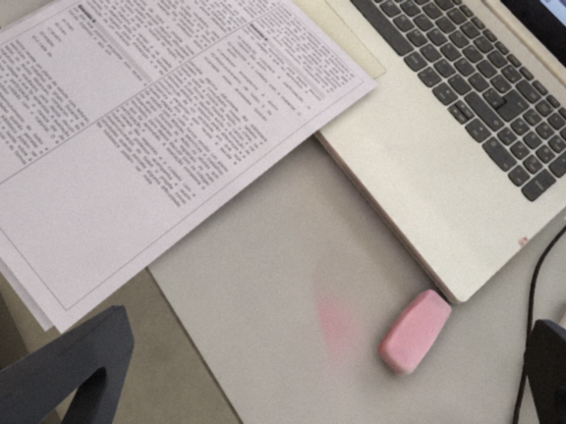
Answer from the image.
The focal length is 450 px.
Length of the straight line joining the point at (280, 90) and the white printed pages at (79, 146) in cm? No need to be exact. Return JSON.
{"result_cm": 15}
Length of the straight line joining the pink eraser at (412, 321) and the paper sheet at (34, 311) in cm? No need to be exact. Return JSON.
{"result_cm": 24}
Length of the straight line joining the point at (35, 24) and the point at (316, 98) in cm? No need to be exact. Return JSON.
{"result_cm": 22}
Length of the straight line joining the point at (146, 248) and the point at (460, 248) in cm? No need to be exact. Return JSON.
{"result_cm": 23}
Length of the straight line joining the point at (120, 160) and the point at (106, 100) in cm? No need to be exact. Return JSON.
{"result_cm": 5}
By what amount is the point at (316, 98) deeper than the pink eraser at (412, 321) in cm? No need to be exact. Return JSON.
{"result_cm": 5}
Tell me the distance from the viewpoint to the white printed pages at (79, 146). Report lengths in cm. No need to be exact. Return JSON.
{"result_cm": 32}
